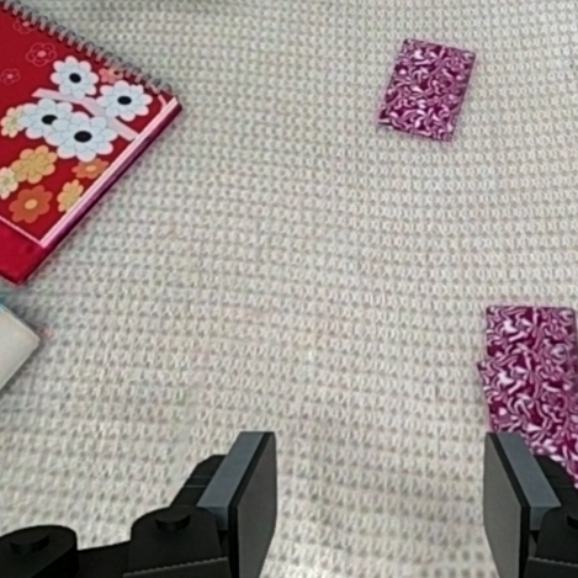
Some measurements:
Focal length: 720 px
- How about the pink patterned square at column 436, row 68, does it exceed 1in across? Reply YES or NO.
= YES.
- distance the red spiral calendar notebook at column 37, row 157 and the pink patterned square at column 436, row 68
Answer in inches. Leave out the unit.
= 11.4
